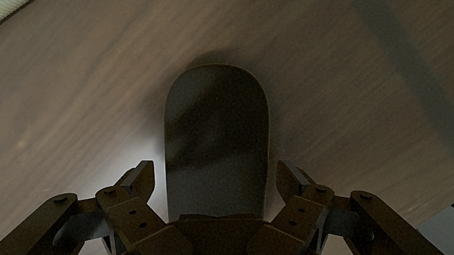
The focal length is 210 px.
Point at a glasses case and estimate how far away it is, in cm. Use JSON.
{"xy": [208, 110], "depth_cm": 12.4}
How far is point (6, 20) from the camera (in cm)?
13.8
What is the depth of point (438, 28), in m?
0.150
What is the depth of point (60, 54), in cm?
14.4
